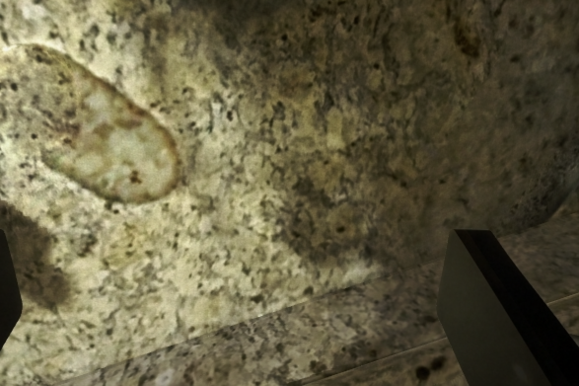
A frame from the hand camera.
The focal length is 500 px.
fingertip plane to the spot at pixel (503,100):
0.25m.
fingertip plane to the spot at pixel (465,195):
0.24m.
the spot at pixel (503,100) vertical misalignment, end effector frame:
Down by 0.05m.
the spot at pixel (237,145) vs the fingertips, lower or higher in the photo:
Higher.
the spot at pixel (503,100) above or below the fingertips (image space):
Above.
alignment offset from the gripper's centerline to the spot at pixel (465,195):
Right by 0.17m, then down by 0.13m.
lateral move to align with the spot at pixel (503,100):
Right by 0.19m.
